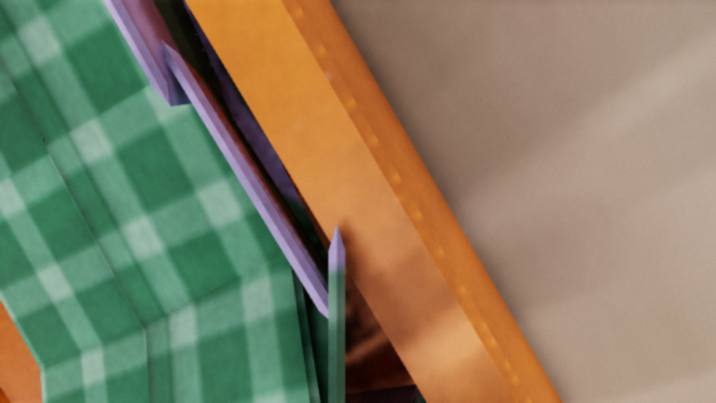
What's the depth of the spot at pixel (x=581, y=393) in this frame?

22.7 centimeters

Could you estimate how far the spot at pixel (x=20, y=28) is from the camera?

24.0 centimeters

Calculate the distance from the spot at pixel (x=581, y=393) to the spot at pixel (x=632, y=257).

5.2 centimeters

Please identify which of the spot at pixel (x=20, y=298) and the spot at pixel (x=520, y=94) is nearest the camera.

The spot at pixel (x=520, y=94)

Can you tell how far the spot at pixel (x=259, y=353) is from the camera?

22.7 centimeters

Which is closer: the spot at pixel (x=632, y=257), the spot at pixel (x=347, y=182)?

The spot at pixel (x=347, y=182)

